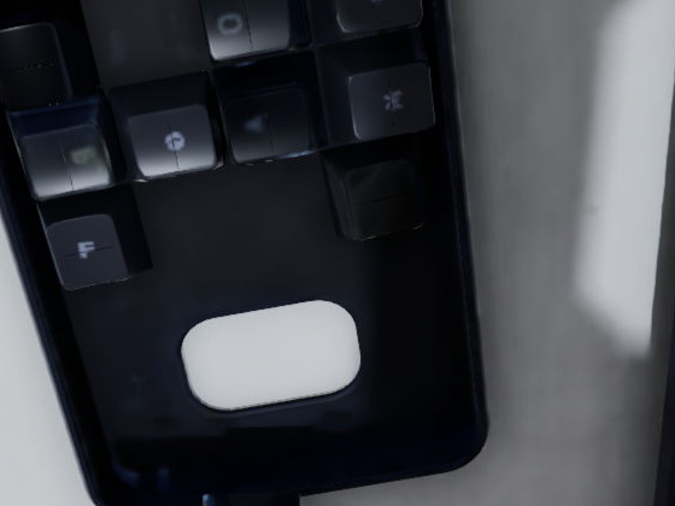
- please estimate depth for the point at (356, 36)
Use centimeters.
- Around 15.7 centimetres
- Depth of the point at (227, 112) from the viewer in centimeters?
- Around 15.6 centimetres
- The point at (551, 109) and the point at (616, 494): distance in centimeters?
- Around 9.2 centimetres
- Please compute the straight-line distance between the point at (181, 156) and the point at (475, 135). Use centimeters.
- Around 5.5 centimetres
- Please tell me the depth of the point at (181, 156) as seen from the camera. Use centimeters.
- Around 15.9 centimetres
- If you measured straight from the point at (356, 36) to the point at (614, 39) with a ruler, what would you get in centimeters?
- Around 4.8 centimetres
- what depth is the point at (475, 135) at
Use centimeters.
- Around 17.6 centimetres
